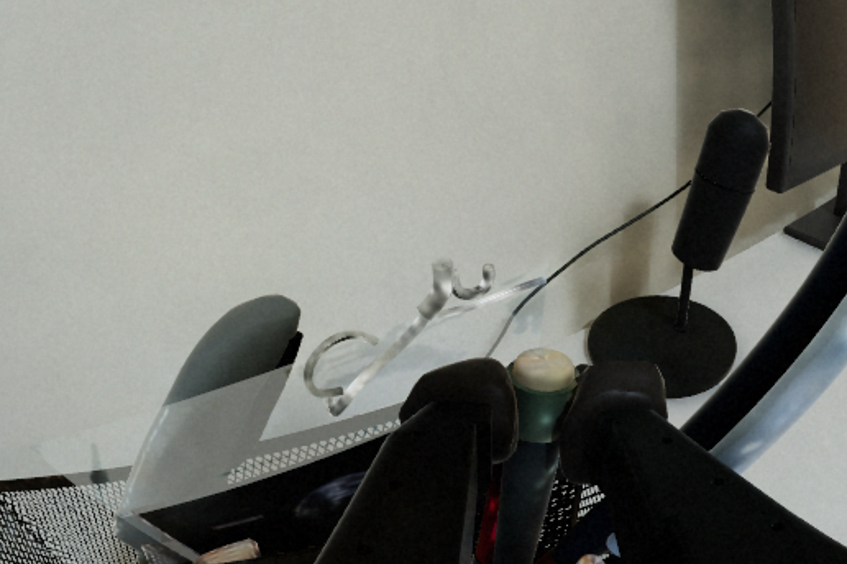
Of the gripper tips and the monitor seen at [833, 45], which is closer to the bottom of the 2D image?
The gripper tips
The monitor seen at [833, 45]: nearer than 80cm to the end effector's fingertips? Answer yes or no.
Yes
